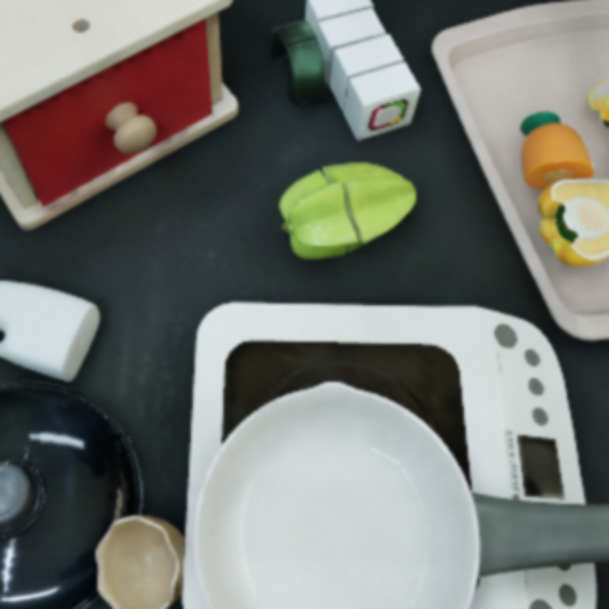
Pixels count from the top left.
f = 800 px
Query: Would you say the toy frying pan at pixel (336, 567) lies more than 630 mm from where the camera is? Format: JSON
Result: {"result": false}
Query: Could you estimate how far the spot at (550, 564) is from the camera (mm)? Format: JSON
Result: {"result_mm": 343}
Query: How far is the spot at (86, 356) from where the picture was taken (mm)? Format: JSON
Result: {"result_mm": 424}
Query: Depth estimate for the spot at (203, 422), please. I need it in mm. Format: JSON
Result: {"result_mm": 382}
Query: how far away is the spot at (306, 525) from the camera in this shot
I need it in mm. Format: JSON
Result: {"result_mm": 364}
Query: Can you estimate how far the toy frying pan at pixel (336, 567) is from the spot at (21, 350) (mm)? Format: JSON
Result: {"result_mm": 182}
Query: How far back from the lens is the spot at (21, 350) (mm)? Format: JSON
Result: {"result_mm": 398}
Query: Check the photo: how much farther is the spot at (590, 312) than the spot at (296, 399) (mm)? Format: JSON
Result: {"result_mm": 89}
